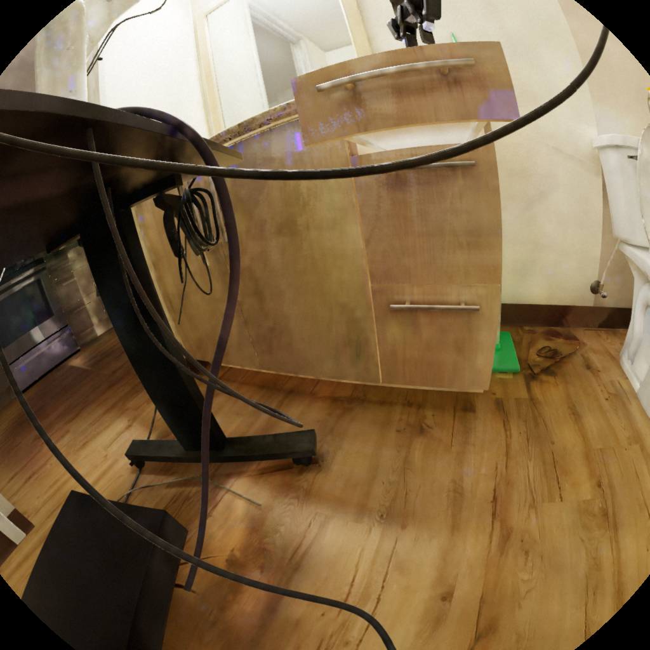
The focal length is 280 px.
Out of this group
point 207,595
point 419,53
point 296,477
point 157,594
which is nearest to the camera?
point 419,53

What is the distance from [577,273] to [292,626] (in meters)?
1.413

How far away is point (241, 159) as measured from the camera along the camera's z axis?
447mm

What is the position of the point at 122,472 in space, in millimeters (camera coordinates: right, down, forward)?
(-671, 490, 678)

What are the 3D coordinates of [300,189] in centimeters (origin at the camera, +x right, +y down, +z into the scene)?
(-5.6, -31.0, 59.4)

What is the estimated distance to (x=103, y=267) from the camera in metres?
0.443

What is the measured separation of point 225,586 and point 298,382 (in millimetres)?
716

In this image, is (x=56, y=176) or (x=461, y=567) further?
(x=461, y=567)

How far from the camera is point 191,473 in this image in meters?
0.675

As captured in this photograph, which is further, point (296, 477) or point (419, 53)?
point (296, 477)

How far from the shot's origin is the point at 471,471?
21.14 inches

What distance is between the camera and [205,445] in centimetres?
40.6

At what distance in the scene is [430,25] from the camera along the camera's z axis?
8.96 inches

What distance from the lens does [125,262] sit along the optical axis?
6.60 inches

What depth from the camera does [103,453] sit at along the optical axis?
757mm

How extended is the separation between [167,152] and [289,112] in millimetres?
350

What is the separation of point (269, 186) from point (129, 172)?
392 mm
